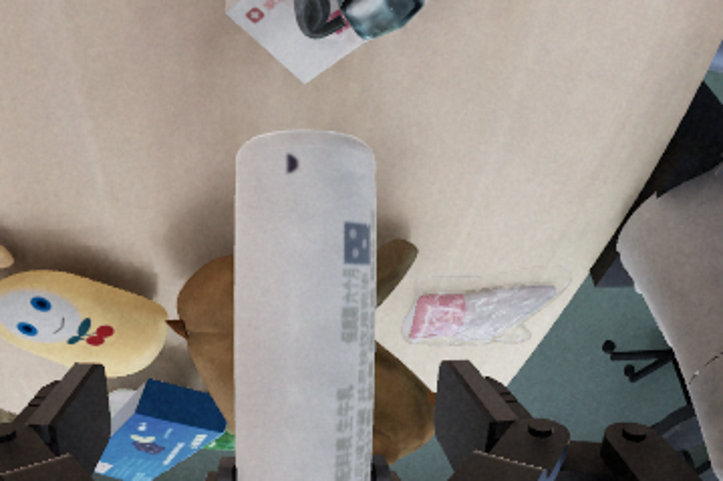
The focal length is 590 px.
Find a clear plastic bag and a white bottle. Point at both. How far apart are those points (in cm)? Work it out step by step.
Clear plastic bag: at (456, 296), depth ≈ 50.8 cm
White bottle: at (303, 351), depth ≈ 18.0 cm
Difference across the image ≈ 15.0 cm
Depth difference = 50.8 - 18.0 = 32.8 cm
Total distance = √(difference across the image² + depth difference²) = √(15.0² + 32.8²) = 36.1 cm
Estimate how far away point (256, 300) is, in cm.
18.7
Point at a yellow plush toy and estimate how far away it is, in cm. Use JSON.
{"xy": [93, 329], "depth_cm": 44.8}
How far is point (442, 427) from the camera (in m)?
0.139
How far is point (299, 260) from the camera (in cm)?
18.2
